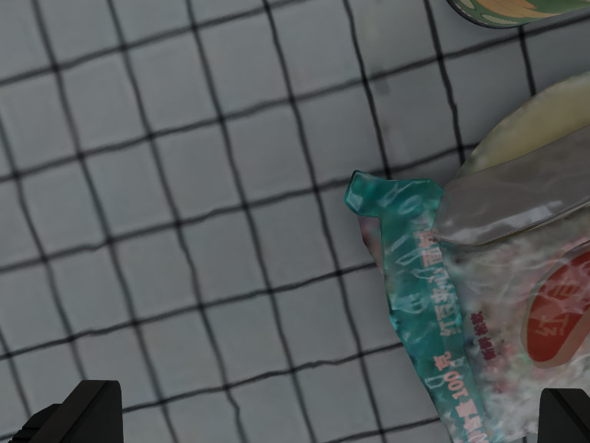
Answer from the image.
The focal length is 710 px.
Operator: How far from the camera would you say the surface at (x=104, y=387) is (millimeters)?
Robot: Approx. 138mm.
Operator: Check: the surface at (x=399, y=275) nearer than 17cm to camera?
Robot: Nope.
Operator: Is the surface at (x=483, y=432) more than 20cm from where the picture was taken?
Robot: Yep.
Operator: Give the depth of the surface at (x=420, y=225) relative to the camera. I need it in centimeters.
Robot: Approx. 34.4cm.
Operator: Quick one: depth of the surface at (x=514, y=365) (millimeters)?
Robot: Approx. 336mm.
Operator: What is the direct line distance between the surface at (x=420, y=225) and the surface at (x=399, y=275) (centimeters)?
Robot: Approx. 2.7cm.
